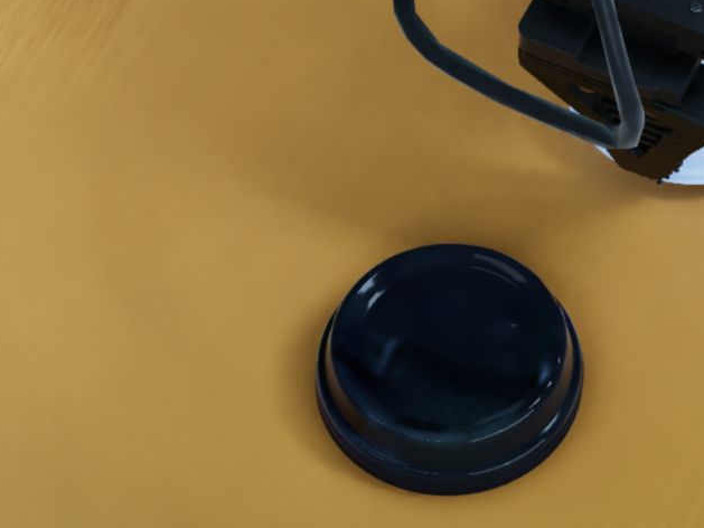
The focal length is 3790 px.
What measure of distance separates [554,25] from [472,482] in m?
0.139

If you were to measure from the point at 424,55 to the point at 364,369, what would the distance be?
107 mm

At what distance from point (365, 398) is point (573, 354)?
0.221 feet

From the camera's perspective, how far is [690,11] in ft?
3.609

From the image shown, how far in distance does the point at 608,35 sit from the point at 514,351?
0.199 m

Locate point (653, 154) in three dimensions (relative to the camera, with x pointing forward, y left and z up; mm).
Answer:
(1168, -93, 34)

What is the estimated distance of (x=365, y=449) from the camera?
1140 millimetres

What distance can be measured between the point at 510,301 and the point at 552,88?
0.066 m

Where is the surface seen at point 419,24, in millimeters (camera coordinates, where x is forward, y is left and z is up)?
(1108, -20, 70)

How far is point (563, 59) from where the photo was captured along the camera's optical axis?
1.118 meters

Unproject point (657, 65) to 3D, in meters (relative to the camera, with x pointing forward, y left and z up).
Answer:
(1.114, -0.090, 0.058)

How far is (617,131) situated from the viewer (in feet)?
3.319

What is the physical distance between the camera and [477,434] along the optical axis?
112.7 cm

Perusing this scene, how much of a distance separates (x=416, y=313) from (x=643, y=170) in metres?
0.088

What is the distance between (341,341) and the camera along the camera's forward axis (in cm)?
114.7

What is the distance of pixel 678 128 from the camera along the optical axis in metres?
1.122

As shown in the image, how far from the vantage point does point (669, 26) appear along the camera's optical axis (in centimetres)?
110.1

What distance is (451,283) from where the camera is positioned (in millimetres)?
1161
